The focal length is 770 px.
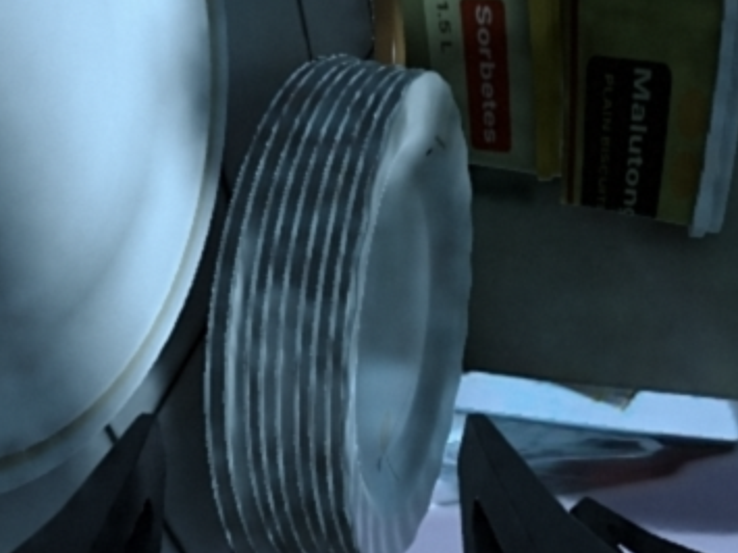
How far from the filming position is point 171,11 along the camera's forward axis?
0.717ft

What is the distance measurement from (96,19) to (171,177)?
0.055 m

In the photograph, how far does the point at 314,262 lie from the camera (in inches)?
10.19

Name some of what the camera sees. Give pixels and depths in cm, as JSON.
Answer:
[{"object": "stacked plates", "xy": [416, 211], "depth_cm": 39.1}]

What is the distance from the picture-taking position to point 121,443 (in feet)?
0.377

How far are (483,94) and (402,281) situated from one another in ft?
0.672

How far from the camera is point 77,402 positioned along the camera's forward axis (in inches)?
7.36

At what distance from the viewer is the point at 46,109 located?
7.08 inches

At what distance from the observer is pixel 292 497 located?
0.882ft

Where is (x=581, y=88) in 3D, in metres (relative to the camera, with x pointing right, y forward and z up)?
(0.146, 0.499, 0.127)

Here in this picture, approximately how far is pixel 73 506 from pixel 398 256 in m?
0.275

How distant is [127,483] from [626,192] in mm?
497

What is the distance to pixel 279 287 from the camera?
261 mm

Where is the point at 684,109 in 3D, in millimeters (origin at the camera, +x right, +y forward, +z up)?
(214, 479, 111)

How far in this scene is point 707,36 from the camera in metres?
0.439
